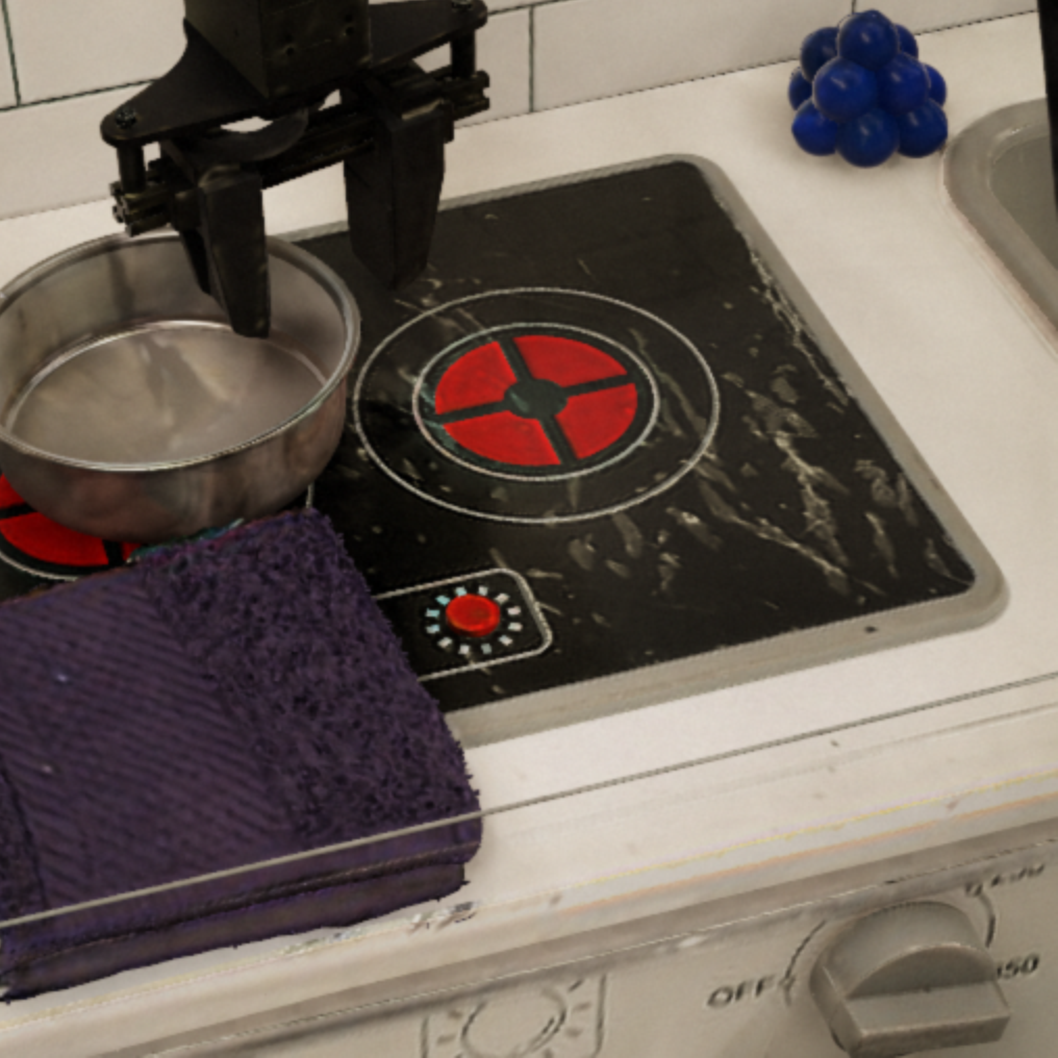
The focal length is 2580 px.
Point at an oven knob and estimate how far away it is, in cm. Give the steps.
Location: (934, 990)
Opposite edges: (810, 994), (995, 964)
Apparent span = sqrt((995 - 810)**2 + (994 - 964)**2) = 187 px
True span ~ 4.2 cm
Distance from the camera = focal length * true span / apparent span = 2580 * 4.2 / 187 = 57.9 cm
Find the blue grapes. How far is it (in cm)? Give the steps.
Location: (875, 90)
Opposite edges: (787, 98), (945, 79)
Apparent span = sqrt((945 - 787)**2 + (98 - 79)**2) = 159 px
True span ~ 4.4 cm
Distance from the camera = focal length * true span / apparent span = 2580 * 4.4 / 159 = 71.4 cm
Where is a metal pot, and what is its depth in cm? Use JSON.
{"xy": [53, 388], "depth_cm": 66.9}
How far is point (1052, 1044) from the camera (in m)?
0.640
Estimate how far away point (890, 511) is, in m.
0.613
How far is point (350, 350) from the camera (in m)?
0.622
